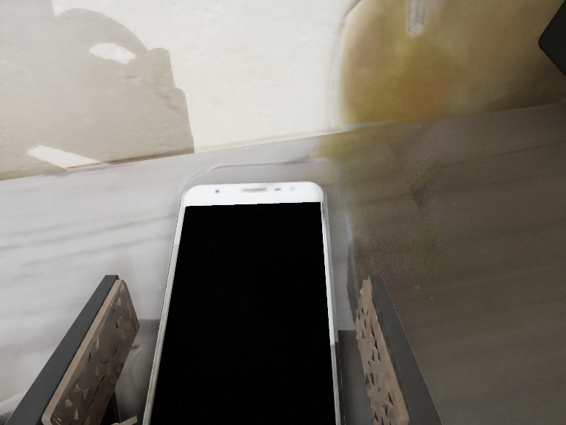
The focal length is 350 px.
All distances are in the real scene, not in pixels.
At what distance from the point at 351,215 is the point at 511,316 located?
0.091m

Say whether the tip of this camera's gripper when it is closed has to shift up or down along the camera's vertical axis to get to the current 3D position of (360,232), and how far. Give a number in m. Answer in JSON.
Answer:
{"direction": "up", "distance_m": 0.021}

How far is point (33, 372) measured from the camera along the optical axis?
0.153m

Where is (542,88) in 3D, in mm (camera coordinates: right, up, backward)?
(248, 119, -338)

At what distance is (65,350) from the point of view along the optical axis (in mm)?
94

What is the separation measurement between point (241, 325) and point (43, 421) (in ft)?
0.267

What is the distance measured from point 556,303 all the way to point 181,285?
18.2cm

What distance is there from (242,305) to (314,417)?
5.3cm

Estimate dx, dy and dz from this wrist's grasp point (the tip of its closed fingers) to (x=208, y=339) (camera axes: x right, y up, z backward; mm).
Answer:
(-18, -22, -26)

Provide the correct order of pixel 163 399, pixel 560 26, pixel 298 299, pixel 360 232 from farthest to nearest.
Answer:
pixel 560 26, pixel 360 232, pixel 298 299, pixel 163 399

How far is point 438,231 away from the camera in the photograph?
0.194 meters

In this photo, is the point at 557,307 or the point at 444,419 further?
the point at 557,307

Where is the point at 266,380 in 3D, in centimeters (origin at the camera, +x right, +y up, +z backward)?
(-0.7, -6.8, -14.2)

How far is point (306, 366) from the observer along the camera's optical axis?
0.145m

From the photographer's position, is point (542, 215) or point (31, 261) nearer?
point (31, 261)

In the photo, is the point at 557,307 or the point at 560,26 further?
the point at 560,26

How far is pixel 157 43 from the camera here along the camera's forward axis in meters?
0.235

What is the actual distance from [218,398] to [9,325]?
106 mm

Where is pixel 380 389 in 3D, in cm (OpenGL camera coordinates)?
(2.7, -4.8, -9.6)

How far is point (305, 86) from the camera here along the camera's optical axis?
0.287 meters

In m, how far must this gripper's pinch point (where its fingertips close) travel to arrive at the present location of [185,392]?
0.049

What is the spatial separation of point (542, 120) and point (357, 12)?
14.6cm

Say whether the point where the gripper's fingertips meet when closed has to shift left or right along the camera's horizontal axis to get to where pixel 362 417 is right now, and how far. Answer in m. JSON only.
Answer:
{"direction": "right", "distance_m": 0.046}

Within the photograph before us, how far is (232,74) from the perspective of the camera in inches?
10.43

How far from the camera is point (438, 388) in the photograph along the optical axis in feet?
0.501

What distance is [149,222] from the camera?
0.632 feet

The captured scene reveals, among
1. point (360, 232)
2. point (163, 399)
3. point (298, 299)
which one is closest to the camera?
point (163, 399)
